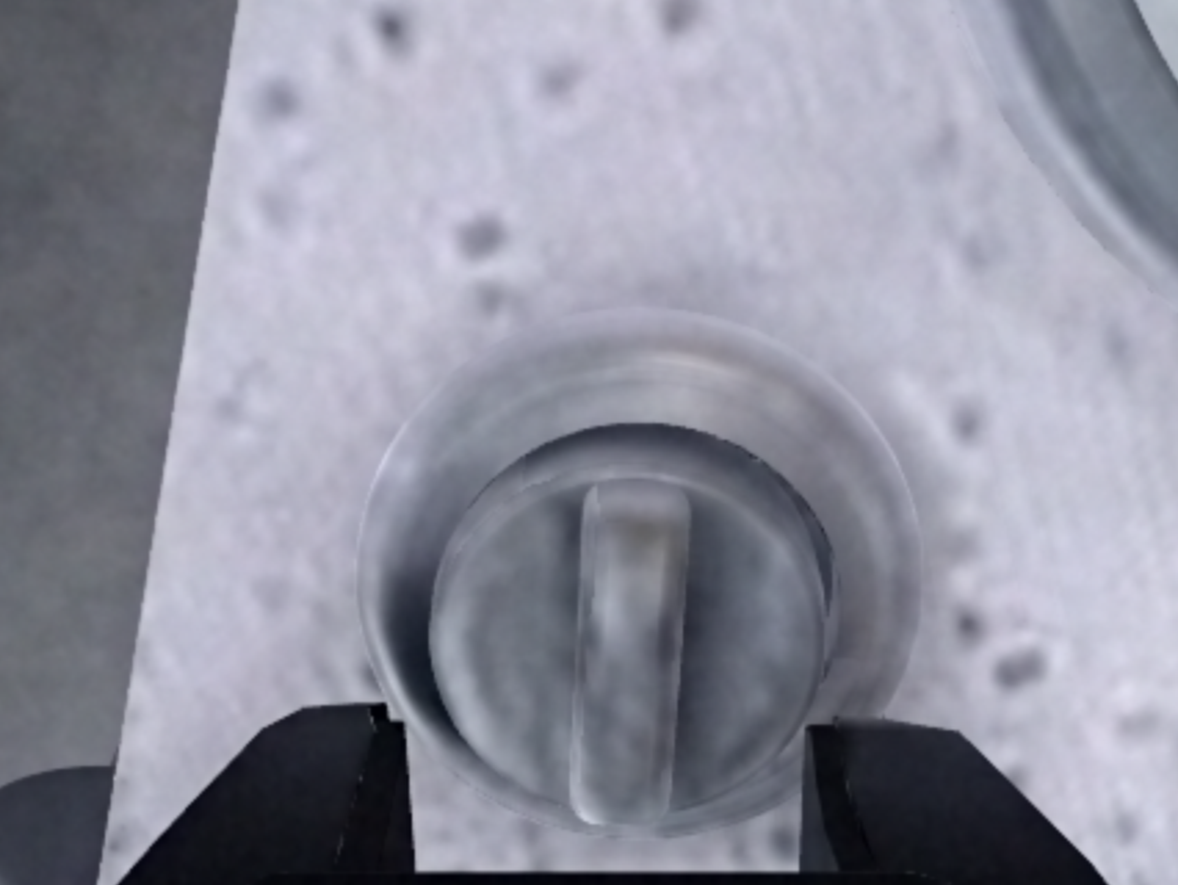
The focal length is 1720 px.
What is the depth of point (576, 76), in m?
0.15
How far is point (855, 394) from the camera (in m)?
0.16
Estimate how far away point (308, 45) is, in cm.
14.7
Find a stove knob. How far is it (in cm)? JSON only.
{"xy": [568, 667], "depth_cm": 15.3}
